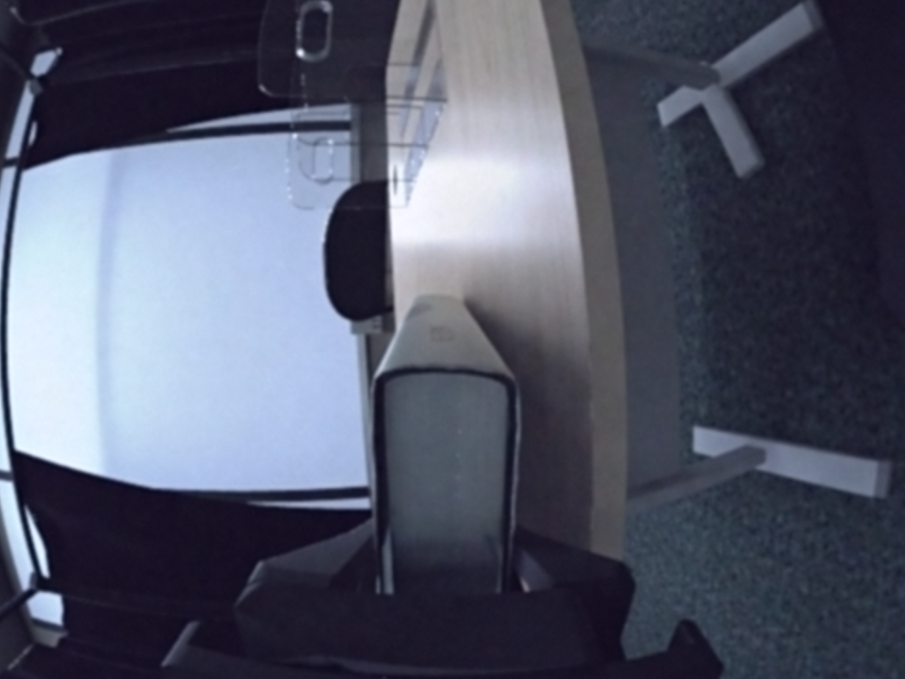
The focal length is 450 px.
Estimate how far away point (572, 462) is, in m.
0.162
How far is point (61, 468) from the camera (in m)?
1.172
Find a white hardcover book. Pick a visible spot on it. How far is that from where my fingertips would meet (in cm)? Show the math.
Where the fingertips would meet: at (440, 528), depth: about 15.2 cm
White hardcover book: at (456, 545), depth: about 11.4 cm
Ahead = object depth - fingertip depth = 11.4 - 15.2 = -3.8 cm
Right of the fingertips: about 0.4 cm
Down from the fingertips: about -1.7 cm
Total distance = sqrt(ahead^2 + right^2 + down^2) = sqrt((-3.8)^2 + 0.4^2 + (-1.7)^2) = 4.2 cm
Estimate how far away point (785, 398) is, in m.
0.617
